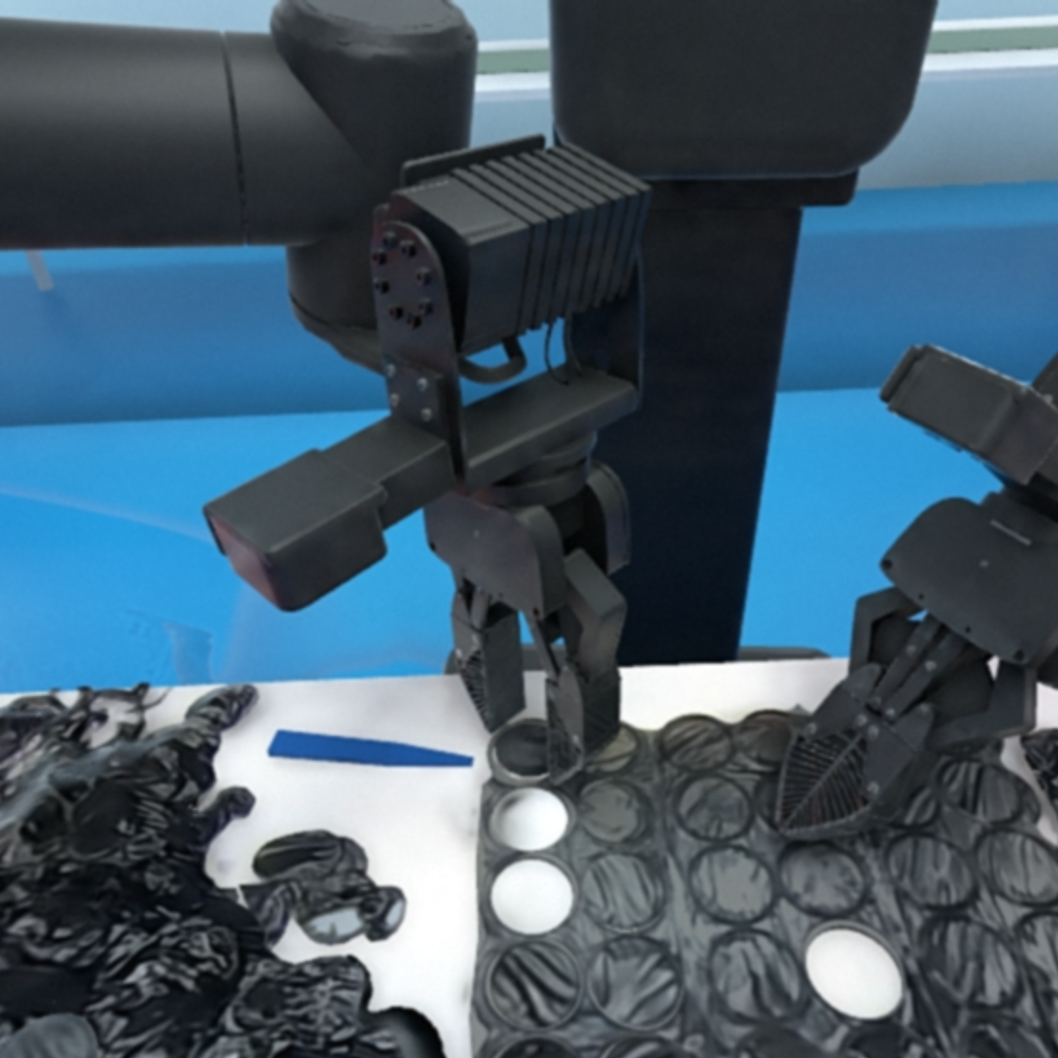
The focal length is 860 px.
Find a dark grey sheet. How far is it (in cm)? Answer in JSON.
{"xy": [944, 874], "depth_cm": 39.2}
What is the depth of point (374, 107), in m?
0.30
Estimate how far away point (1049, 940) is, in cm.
36.5
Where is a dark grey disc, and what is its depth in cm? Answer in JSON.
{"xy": [618, 813], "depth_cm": 42.4}
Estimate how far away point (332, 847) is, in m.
0.42
